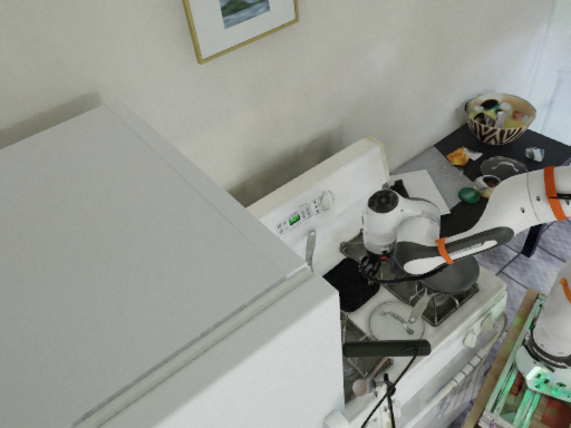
Measured from the camera, the grey placemat near column 434, row 161 is 2.30 meters away.
Looking through the camera, the patterned bowl near column 516, row 114 is about 2.34 meters away.
The z-distance from the camera to the surface at column 563, row 233 is 2.85 meters.
The distance between the lens and the surface at column 134, row 7 is 1.16 meters.
